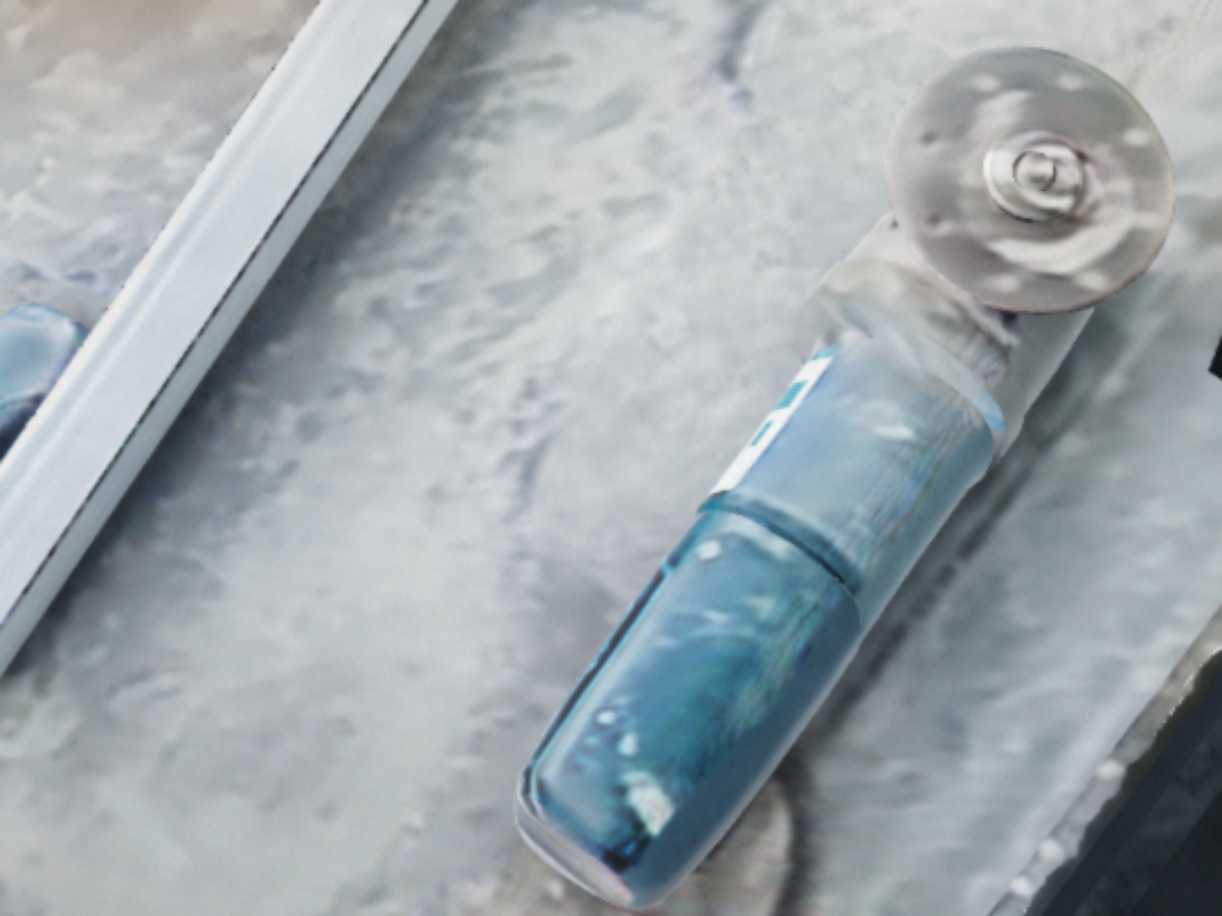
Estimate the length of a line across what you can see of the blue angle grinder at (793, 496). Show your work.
Real size ~ 29.2 cm
Opposite edges: (531, 848), (1109, 74)
Apparent size = sqrt((1109 - 531)**2 + (848 - 74)**2) = 966 px
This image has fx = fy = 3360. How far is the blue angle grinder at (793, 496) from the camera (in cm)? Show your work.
Depth = focal length * real size / apparent size = 3360 * 29.2 / 966 = 101.6 cm
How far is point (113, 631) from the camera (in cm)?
104.1
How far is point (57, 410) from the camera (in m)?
1.031
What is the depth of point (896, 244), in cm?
101.5
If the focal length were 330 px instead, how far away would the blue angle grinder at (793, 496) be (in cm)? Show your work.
Depth = focal length * real size / apparent size = 330 * 29.2 / 966 = 10.0 cm
